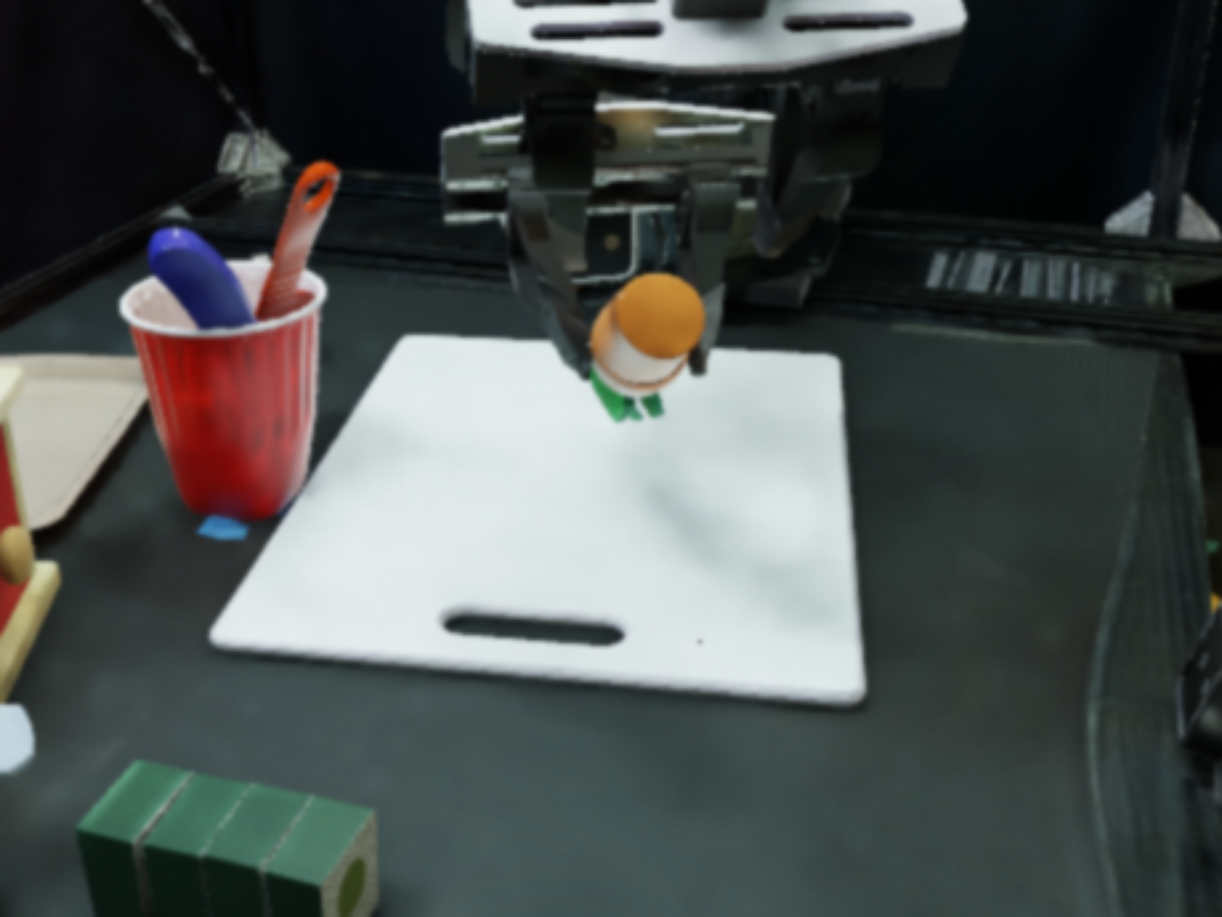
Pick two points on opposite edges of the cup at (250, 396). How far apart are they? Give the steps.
Physical span ≈ 8.1 cm
Edge pixels: (149, 400), (315, 394)
Span in pixels = √((315 − 149)² + (400 − 394)²) = 166 px
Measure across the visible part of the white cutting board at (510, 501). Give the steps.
Physical span ≈ 27.5 cm
Edge pixels: (308, 483), (852, 532)
Span in pixels = √((852 − 308)² + (532 − 483)²) = 546 px
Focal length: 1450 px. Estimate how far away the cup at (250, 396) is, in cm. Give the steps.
Distance = focal length × physical span / span in pixels = 1450 × 8.1 / 166 = 70.8 cm
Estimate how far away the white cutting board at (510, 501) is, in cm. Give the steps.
Distance = focal length × physical span / span in pixels = 1450 × 27.5 / 546 = 73.0 cm
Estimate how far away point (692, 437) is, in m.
0.795
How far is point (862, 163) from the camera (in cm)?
46.7
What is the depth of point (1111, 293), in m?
1.005
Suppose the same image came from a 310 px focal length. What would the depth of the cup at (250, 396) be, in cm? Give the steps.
Distance = focal length × physical span / span in pixels = 310 × 8.1 / 166 = 15.1 cm
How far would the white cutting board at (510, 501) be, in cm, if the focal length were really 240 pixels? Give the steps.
Distance = focal length × physical span / span in pixels = 240 × 27.5 / 546 = 12.1 cm
